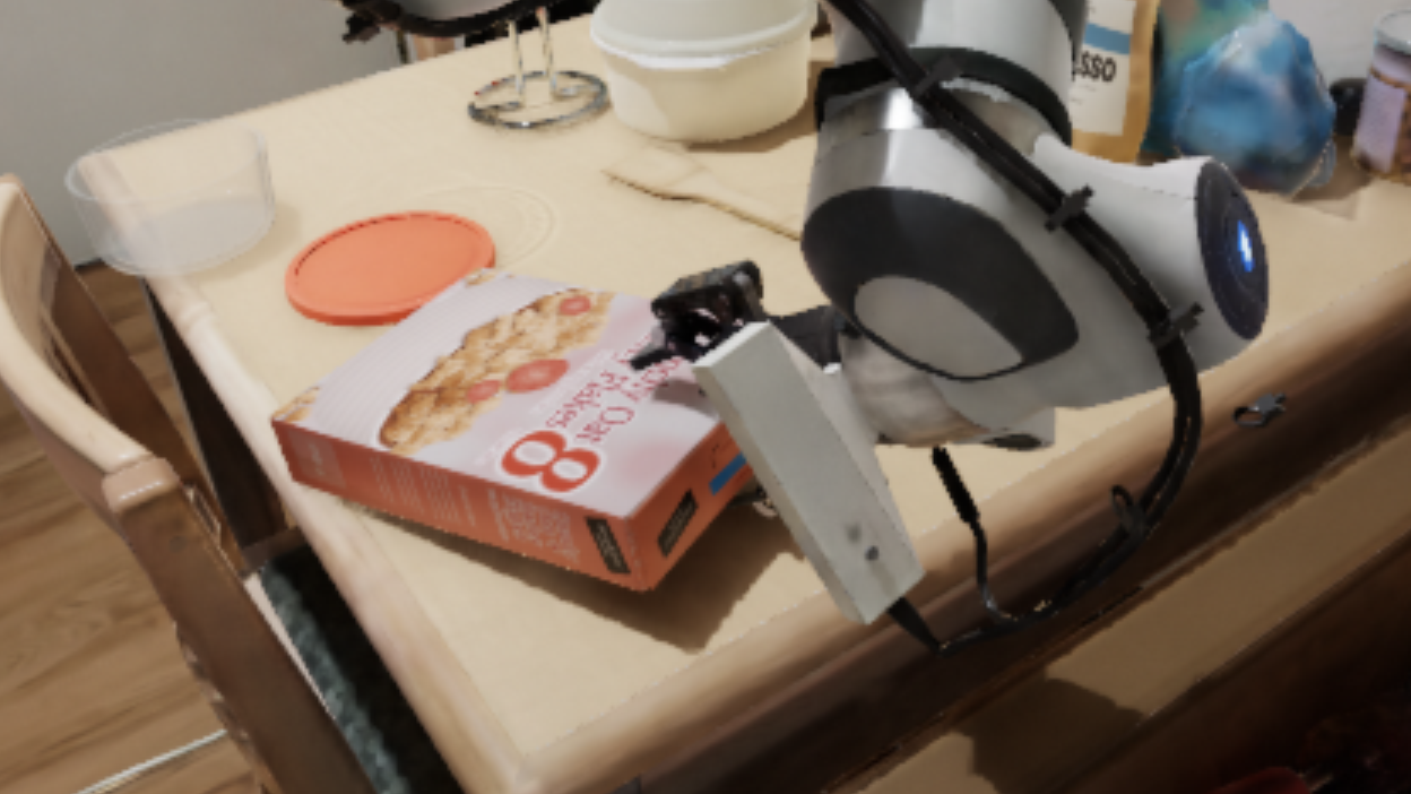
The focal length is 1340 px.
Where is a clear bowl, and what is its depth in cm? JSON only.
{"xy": [181, 174], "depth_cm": 113.5}
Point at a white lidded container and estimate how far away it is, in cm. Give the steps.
Pixel: (646, 106)
Endpoints: (611, 86), (806, 77)
Span in pixels = √((806 − 611)² + (86 − 77)²) = 195 px
Real span ≈ 17.6 cm
Distance = focal length × real span ÷ span in pixels = 1340 × 17.6 ÷ 195 = 120.9 cm
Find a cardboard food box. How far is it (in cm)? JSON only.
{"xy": [527, 469], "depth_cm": 69.8}
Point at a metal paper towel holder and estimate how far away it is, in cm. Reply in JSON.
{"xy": [479, 117], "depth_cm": 124.8}
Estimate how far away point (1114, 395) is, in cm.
53.1
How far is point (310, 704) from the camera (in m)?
0.77
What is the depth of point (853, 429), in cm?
58.8
